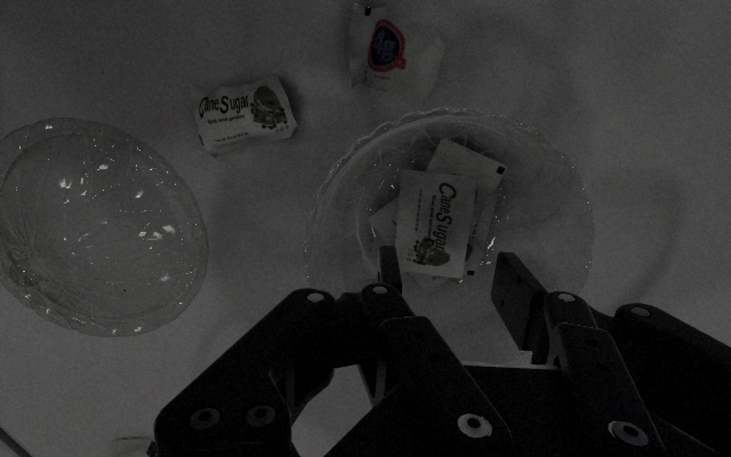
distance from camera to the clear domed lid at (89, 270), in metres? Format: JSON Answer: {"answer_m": 0.204}
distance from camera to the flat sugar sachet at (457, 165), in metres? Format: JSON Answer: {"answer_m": 0.200}
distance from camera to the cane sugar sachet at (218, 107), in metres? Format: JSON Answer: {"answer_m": 0.202}
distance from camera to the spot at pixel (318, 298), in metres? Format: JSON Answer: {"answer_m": 0.115}
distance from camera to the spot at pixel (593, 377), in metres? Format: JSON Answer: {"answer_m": 0.083}
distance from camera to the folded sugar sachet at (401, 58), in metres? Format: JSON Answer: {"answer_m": 0.199}
